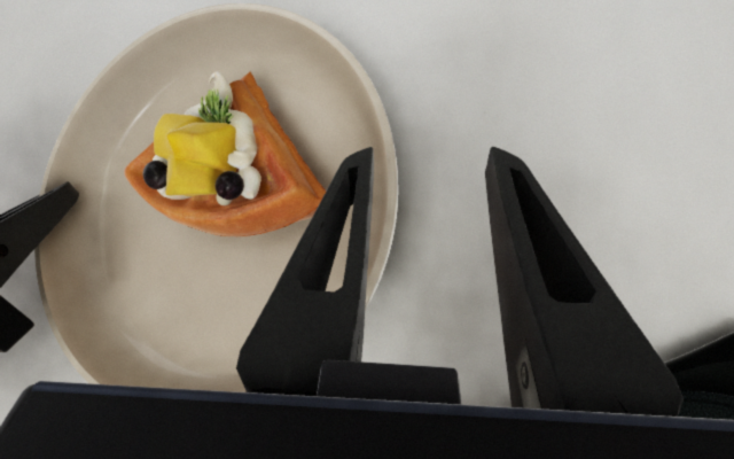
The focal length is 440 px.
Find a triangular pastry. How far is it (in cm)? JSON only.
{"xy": [211, 155], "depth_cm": 18.6}
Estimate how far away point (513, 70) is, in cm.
21.5
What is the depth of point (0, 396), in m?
0.28
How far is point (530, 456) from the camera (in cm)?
4.5
